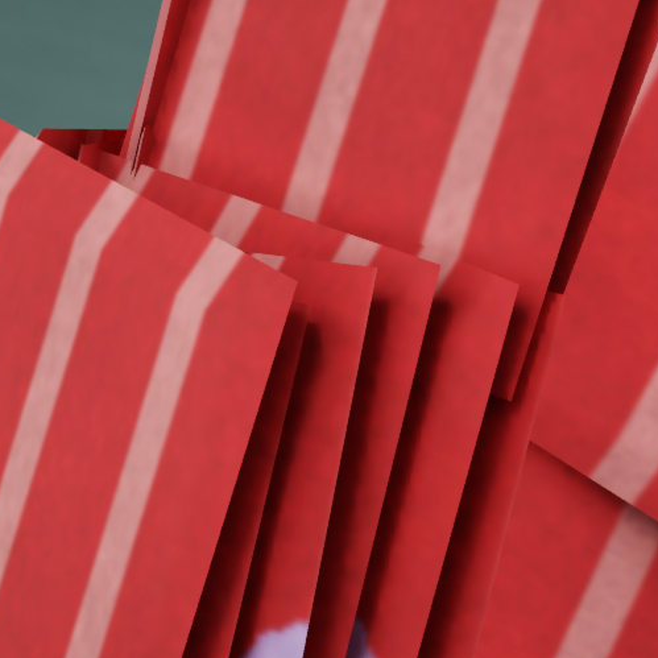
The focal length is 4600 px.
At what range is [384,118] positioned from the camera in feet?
1.43

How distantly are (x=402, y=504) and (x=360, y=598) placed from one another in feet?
0.03

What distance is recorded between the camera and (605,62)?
0.41 metres

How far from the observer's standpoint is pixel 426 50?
43.2cm

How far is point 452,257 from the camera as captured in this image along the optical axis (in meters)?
0.42

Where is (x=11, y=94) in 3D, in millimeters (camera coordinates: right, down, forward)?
(-68, -50, 985)

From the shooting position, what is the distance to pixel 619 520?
573 mm

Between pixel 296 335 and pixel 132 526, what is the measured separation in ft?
0.08

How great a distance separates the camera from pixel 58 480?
0.44 metres

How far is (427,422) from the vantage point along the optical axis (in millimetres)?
412

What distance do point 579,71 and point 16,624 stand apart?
78mm

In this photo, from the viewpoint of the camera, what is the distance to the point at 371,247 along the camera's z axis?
422 millimetres

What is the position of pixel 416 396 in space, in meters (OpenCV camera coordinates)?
(0.008, 0.006, 0.415)

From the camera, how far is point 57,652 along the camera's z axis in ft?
1.41

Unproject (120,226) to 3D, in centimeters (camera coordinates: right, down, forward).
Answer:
(-2.0, -1.0, 43.9)
